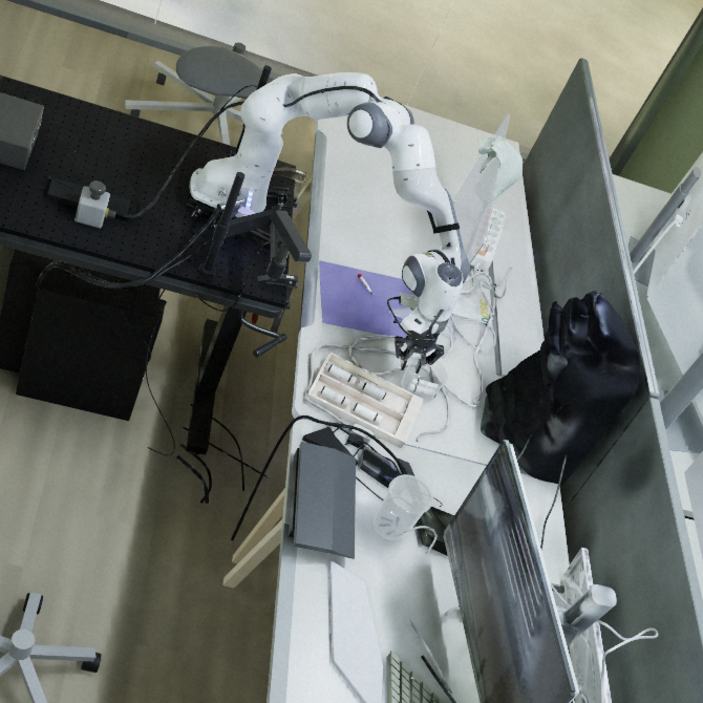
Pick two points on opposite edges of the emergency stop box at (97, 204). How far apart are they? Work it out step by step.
Real span ≈ 12.0 cm
Edge pixels: (92, 226), (103, 184)
Span in pixels = √((103 − 92)² + (226 − 184)²) = 43 px
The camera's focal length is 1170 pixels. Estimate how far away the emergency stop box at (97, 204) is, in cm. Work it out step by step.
Depth = focal length × real span ÷ span in pixels = 1170 × 12.0 ÷ 43 = 326.5 cm
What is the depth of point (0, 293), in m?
3.62
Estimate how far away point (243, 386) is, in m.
3.98
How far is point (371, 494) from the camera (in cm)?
289.6
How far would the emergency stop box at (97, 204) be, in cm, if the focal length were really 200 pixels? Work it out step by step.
Depth = focal length × real span ÷ span in pixels = 200 × 12.0 ÷ 43 = 55.8 cm
